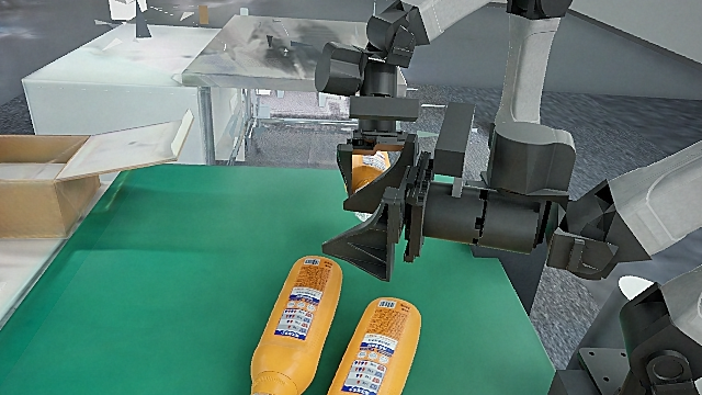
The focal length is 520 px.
Seen from the camera, the orange bottle near (377, 339) lies at a depth of 26.7 in.
Point (79, 315) is at a depth of 30.6 in.
A straight line from the cardboard box near (72, 166) to point (121, 189) would be 6.5 in long.
From the lens, the cardboard box near (72, 166) is about 37.8 in away.
Point (116, 142) lies at roughly 40.9 in from the camera.
Point (648, 233) has a depth from the camera of 17.1 in.
The z-distance from the camera to point (199, 172) is 47.7 in.
From the lens, point (121, 189) is about 44.1 in away.
